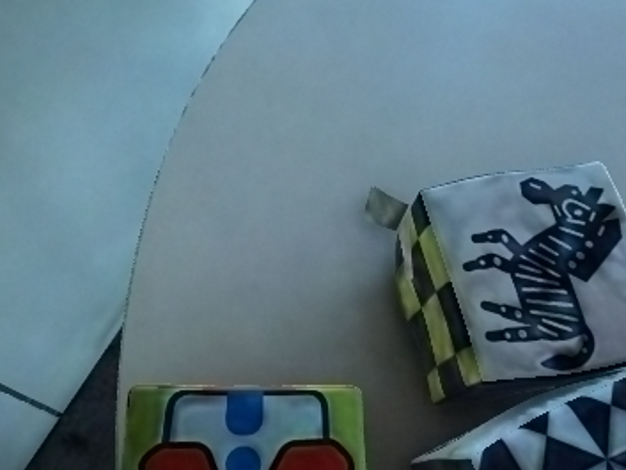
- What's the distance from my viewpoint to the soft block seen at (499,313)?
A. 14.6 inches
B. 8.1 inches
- B
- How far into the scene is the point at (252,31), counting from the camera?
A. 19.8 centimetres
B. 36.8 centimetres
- B
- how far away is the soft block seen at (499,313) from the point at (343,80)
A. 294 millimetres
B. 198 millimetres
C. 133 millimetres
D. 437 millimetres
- B
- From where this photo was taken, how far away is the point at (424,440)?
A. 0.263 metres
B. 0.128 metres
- A
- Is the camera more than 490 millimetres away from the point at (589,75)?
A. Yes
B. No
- B
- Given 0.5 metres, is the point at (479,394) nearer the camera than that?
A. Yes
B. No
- A
